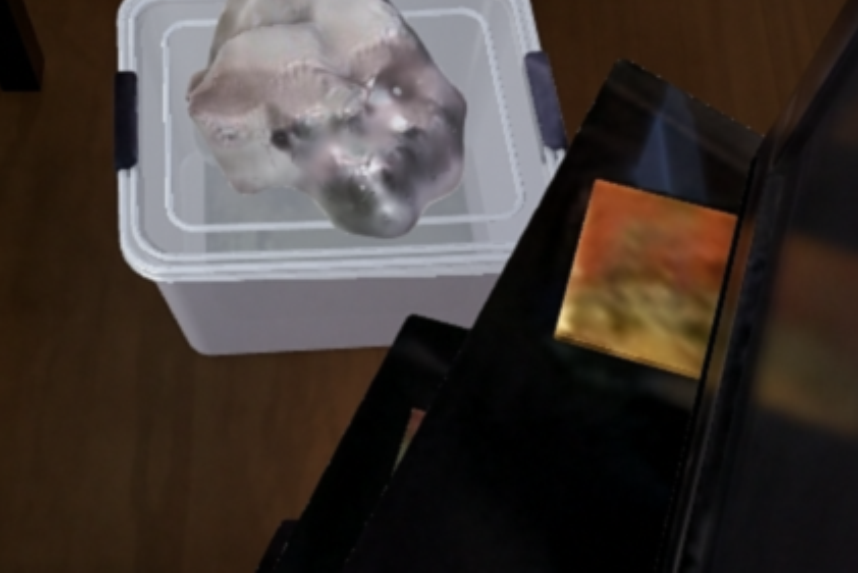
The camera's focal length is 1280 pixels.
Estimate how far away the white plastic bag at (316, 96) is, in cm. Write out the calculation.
Physical size ≈ 28.4 cm
Endpoints: (214, 31), (458, 187)
Apparent size = √((458 - 214)² + (187 - 31)²) = 290 px
Depth = focal length · physical size / apparent size = 1280 · 28.4 / 290 = 125.4 cm
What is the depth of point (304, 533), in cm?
104.9
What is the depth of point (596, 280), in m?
0.870
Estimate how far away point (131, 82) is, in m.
1.297
